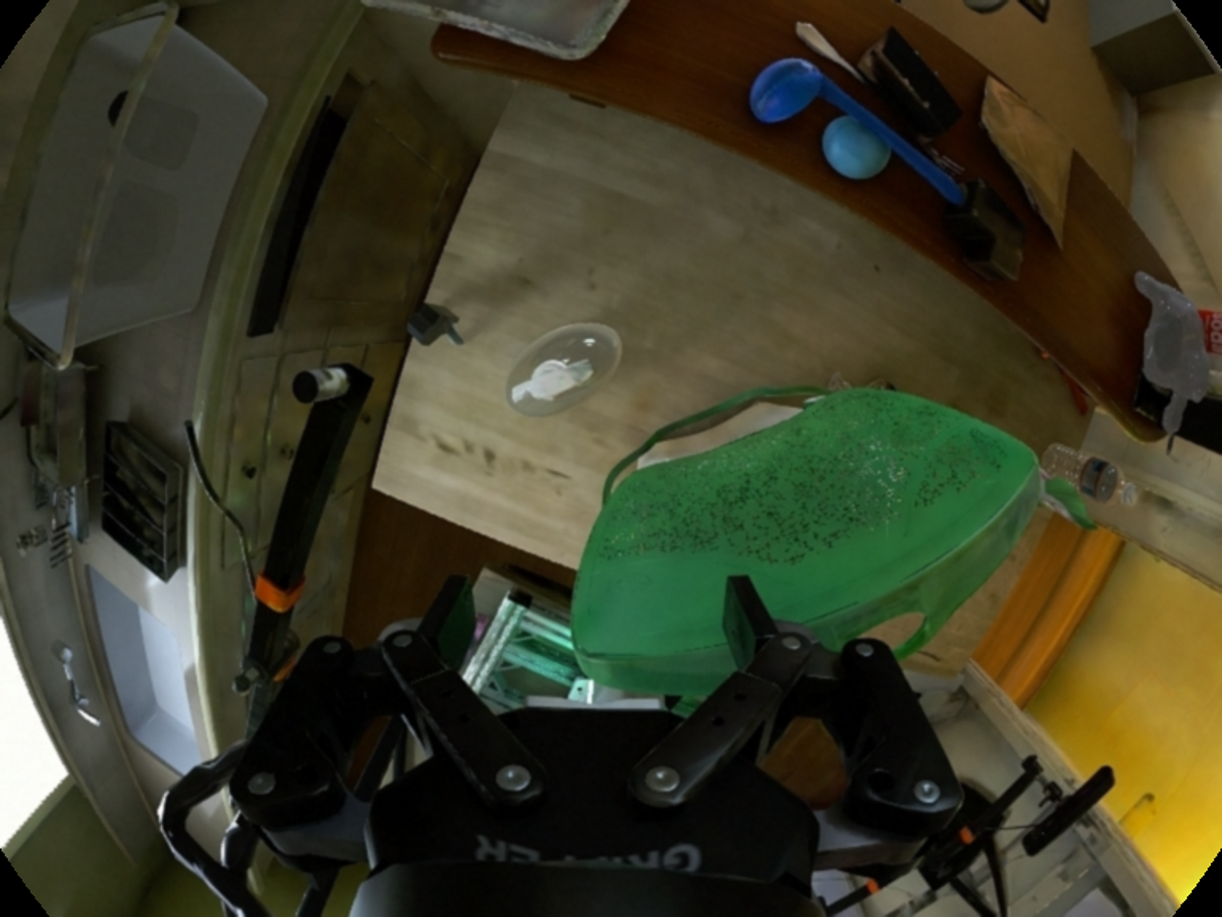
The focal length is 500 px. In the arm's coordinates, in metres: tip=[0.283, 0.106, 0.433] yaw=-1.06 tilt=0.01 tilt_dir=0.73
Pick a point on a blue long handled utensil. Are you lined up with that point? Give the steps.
Blue long handled utensil: at (777, 93)
Going straight down, the gripper lands at: (608, 401)
Gap right in the image ≈ 0.141 m
Gap up in the image ≈ 0.299 m
Image right, in the arm's axes = (cos(yaw), sin(yaw)) = (cos(-1.06), sin(-1.06)) = (0.489, -0.872)
Image up, in the arm's axes = (-sin(yaw), cos(yaw)) = (0.872, 0.489)
Move = gap right · image right + gap up · image up = 0.141 · (0.489, -0.872) + 0.299 · (0.872, 0.489) = (0.330, 0.023) m
Goal = tip + move = (0.283, 0.106) + (0.330, 0.023) = (0.613, 0.129) m
Distance to move = √(0.330² + 0.023²) = 0.331 m
Lined up (within 0.02 m)? 0.331 ≥ 0.02, so no
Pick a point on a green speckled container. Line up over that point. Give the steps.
Green speckled container: at (867, 583)
Going straight down, the gripper lands at: (608, 401)
Gap right in the image ≈ 0.111 m
Gap up in the image ≈ -0.010 m
Image right, in the arm's axes = (cos(yaw), sin(yaw)) = (cos(-1.06), sin(-1.06)) = (0.489, -0.872)
Image up, in the arm's axes = (-sin(yaw), cos(yaw)) = (0.872, 0.489)
Move = gap right · image right + gap up · image up = 0.111 · (0.489, -0.872) + (-0.010) · (0.872, 0.489) = (0.046, -0.102) m
Goal = tip + move = (0.283, 0.106) + (0.046, -0.102) = (0.329, 0.004) m
Distance to move = √(0.046² + (-0.102)²) = 0.112 m
Lined up already (within 0.02 m)? 0.112 ≥ 0.02, so no
